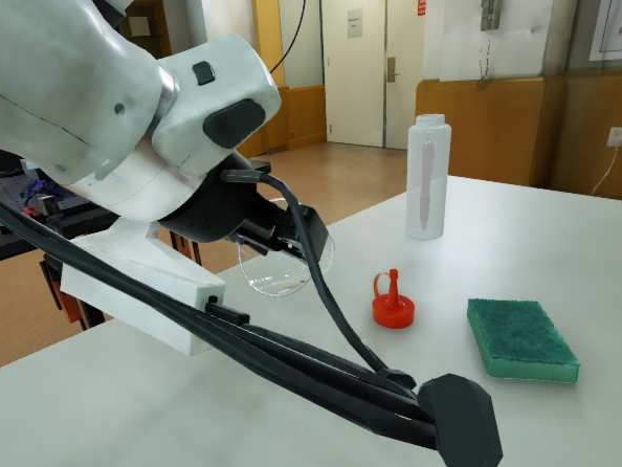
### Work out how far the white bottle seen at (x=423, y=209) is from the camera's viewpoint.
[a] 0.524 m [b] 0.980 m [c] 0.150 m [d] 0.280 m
a

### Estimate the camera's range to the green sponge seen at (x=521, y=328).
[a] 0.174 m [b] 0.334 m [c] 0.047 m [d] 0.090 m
b

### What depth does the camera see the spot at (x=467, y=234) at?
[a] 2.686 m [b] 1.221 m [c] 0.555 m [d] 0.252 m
c

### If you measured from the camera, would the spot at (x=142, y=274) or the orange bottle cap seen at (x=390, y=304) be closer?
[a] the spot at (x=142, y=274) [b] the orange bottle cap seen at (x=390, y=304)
a

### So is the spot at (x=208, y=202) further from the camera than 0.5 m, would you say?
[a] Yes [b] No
b

